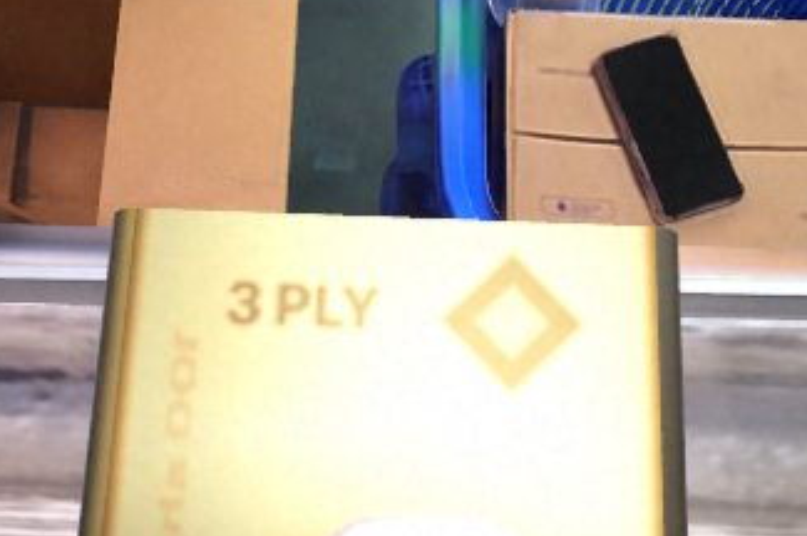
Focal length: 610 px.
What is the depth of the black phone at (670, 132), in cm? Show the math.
Real size ≈ 16.6 cm
Edge pixels: (634, 42), (704, 213)
Apparent size = √((704 - 634)² + (213 - 42)²) = 185 px
Distance from the camera = focal length × real size / apparent size = 610 × 16.6 / 185 = 54.7 cm
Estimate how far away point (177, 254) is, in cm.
7.1
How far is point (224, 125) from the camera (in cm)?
37.8
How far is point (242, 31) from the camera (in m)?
0.388
